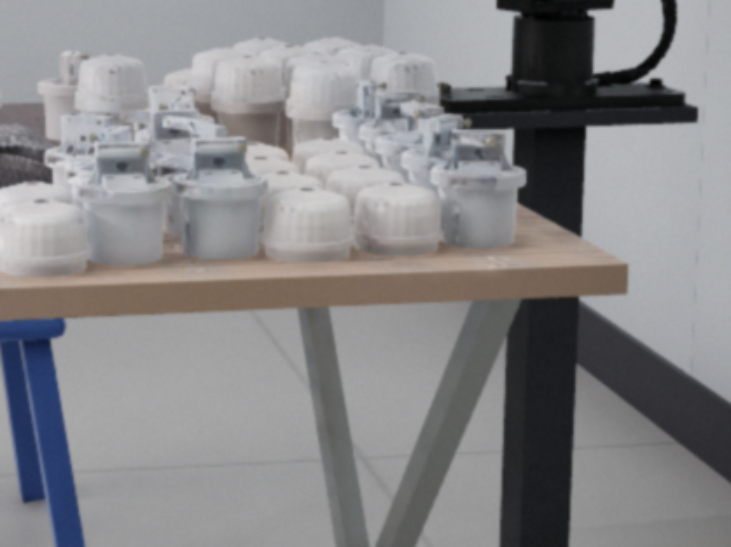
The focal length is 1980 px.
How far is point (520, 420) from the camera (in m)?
1.57
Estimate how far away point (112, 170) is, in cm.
101.1
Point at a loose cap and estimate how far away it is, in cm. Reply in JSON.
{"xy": [37, 231], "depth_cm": 96.9}
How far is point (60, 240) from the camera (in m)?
0.97
